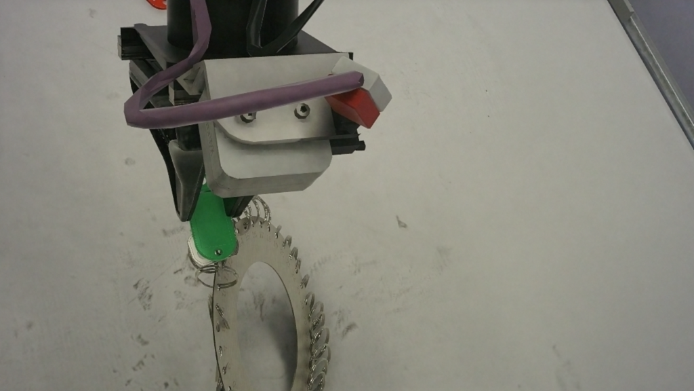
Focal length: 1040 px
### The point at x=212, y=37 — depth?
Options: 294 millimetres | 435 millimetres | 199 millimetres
435 millimetres

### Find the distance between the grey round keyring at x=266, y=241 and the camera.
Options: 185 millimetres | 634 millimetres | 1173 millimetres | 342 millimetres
634 millimetres

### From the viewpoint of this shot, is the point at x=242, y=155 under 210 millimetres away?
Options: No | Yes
No

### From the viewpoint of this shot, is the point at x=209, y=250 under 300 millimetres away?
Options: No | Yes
No

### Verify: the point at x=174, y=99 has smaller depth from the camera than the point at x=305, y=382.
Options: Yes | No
Yes

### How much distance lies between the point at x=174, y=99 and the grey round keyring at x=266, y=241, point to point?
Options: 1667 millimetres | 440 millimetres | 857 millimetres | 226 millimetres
226 millimetres

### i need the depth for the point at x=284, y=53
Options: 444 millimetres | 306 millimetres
444 millimetres

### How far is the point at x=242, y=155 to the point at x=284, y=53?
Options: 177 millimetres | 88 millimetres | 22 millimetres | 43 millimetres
88 millimetres

